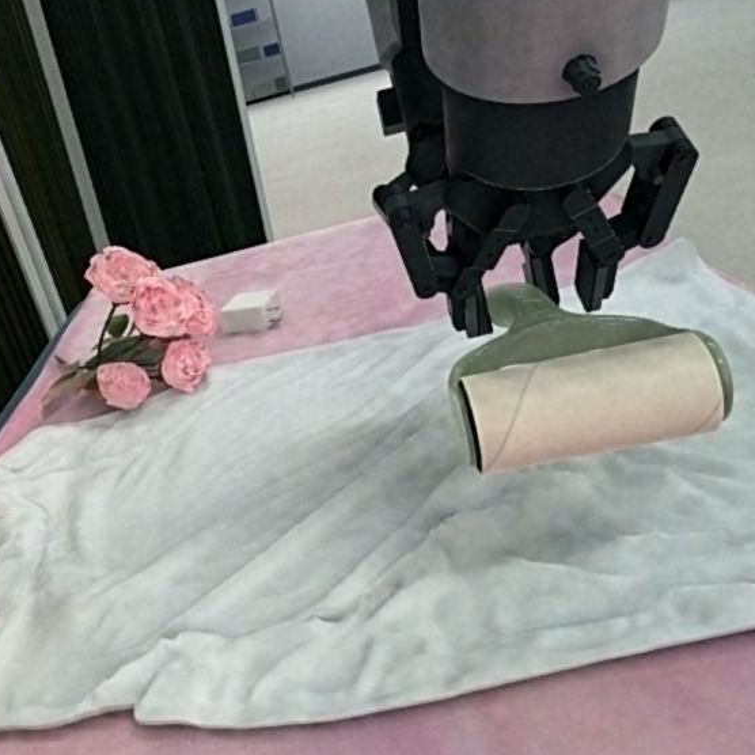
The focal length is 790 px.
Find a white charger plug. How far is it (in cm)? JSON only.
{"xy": [261, 310], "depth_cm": 81.5}
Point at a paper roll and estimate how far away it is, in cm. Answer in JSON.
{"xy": [689, 397], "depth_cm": 32.2}
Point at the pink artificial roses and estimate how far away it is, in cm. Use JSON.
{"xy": [188, 308], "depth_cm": 72.1}
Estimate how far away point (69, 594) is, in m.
0.475
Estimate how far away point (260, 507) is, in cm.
51.7
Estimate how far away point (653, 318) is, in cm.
62.2
